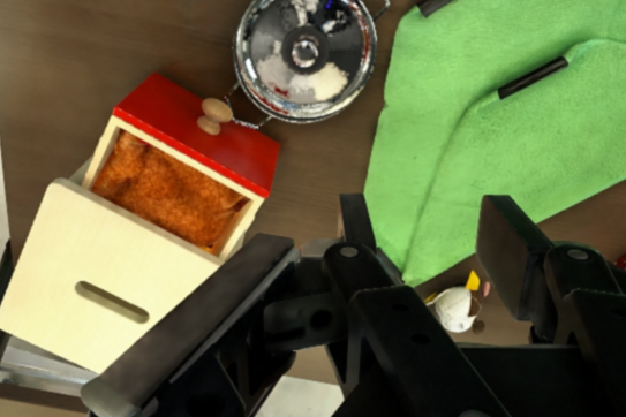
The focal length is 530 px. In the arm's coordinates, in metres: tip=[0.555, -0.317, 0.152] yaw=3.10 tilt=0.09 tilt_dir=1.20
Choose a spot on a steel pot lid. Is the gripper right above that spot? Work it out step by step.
Steel pot lid: pixel (302, 65)
Where the gripper would land: (368, 55)
Gap right in the image ≈ -0.045 m
Gap up in the image ≈ -0.004 m
Image right, in the arm's axes = (cos(yaw), sin(yaw)) = (cos(3.10), sin(3.10)) = (-0.999, 0.042)
Image up, in the arm's axes = (-sin(yaw), cos(yaw)) = (-0.042, -0.999)
Move = gap right × image right + gap up × image up = -0.045 × (-0.999, 0.042) + (-0.004) × (-0.042, -0.999) = (0.045, 0.002) m
New position = tip + move = (0.555, -0.317) + (0.045, 0.002) = (0.600, -0.315) m
Distance to move = √(0.045² + 0.002²) = 0.045 m
Lined up (within 0.02 m)? 0.045 ≥ 0.02, so no
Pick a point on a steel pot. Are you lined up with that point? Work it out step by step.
Steel pot: pixel (285, 116)
Where the gripper would land: (368, 55)
Gap right in the image ≈ -0.059 m
Gap up in the image ≈ -0.045 m
Image right, in the arm's axes = (cos(yaw), sin(yaw)) = (cos(3.10), sin(3.10)) = (-0.999, 0.042)
Image up, in the arm's axes = (-sin(yaw), cos(yaw)) = (-0.042, -0.999)
Move = gap right × image right + gap up × image up = -0.059 × (-0.999, 0.042) + (-0.045) × (-0.042, -0.999) = (0.061, 0.042) m
New position = tip + move = (0.555, -0.317) + (0.061, 0.042) = (0.616, -0.275) m
Distance to move = √(0.061² + 0.042²) = 0.074 m
Lined up (within 0.02 m)? 0.074 ≥ 0.02, so no
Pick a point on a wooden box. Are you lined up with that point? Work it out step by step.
Wooden box: pixel (91, 295)
Where the gripper would land: (368, 55)
Gap right in the image ≈ -0.203 m
Gap up in the image ≈ -0.161 m
Image right, in the arm's axes = (cos(yaw), sin(yaw)) = (cos(3.10), sin(3.10)) = (-0.999, 0.042)
Image up, in the arm's axes = (-sin(yaw), cos(yaw)) = (-0.042, -0.999)
Move = gap right × image right + gap up × image up = -0.203 × (-0.999, 0.042) + (-0.161) × (-0.042, -0.999) = (0.210, 0.152) m
New position = tip + move = (0.555, -0.317) + (0.210, 0.152) = (0.765, -0.165) m
Distance to move = √(0.210² + 0.152²) = 0.259 m
Lined up (within 0.02 m)? 0.259 ≥ 0.02, so no
